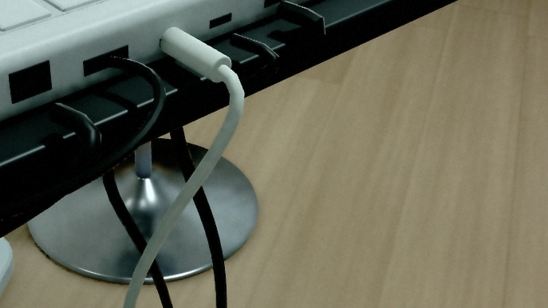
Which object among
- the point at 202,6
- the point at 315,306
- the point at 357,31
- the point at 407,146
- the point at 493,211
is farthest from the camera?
the point at 407,146

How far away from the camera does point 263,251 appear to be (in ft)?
4.628

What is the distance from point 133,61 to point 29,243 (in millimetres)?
1215

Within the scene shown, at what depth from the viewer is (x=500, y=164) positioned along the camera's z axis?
165.3 centimetres

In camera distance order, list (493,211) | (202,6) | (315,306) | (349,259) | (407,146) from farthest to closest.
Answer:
(407,146), (493,211), (349,259), (315,306), (202,6)

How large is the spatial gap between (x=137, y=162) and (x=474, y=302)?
57.1 cm

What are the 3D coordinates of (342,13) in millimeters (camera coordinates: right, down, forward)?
(23, -46, 292)

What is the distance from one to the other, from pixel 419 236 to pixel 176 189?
1.343 ft

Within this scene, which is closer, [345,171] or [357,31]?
[357,31]

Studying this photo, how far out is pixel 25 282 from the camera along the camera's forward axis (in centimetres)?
131.9

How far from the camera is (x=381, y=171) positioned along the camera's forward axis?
1611 millimetres

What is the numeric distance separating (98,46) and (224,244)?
3.849 feet

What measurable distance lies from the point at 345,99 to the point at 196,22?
1559 mm

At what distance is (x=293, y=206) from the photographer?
1510 millimetres

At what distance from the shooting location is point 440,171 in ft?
5.321

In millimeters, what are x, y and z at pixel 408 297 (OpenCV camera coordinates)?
(206, 219, 1349)

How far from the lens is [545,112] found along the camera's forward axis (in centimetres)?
181.6

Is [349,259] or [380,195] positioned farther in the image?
[380,195]

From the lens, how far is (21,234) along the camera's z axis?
1405mm

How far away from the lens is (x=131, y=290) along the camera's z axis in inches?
11.11

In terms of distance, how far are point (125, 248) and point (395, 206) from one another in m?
0.473

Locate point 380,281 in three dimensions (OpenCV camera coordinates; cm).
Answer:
(16.5, 19.8, 137.3)

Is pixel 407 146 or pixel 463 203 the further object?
pixel 407 146
